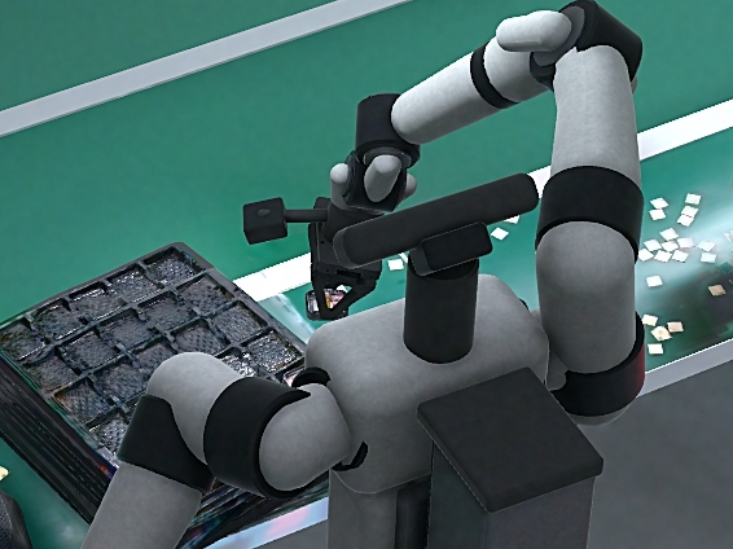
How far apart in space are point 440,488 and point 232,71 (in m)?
1.23

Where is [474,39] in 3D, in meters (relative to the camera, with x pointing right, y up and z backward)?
(0.131, 0.285, -3.826)

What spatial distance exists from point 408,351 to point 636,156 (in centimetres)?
26.4

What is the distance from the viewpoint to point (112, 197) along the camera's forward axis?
141.06 inches

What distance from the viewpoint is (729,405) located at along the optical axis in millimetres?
4400

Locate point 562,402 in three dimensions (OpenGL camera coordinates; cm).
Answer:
(17.2, -11.2, -276.8)

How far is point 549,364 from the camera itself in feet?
8.95

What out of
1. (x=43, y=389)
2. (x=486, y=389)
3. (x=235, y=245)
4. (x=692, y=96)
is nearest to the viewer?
(x=486, y=389)

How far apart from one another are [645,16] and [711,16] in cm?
8.1

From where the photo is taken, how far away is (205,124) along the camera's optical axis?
3.69 meters

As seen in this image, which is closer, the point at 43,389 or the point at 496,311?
the point at 496,311

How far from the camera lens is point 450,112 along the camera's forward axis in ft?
9.75

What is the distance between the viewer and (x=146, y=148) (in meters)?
3.65

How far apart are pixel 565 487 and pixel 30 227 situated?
1.13 meters

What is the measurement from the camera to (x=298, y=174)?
3625mm

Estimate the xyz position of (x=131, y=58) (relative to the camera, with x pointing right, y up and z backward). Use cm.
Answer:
(-28.2, 25.9, -377.2)

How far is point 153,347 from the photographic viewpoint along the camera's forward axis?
323.9cm

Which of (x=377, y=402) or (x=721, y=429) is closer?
(x=377, y=402)

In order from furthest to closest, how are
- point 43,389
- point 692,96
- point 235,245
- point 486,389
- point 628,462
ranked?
point 628,462 > point 692,96 > point 235,245 > point 43,389 > point 486,389

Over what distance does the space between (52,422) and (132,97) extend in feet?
2.15

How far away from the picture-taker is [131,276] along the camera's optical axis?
333.2 cm

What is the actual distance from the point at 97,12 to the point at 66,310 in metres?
0.66

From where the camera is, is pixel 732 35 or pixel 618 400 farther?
pixel 732 35
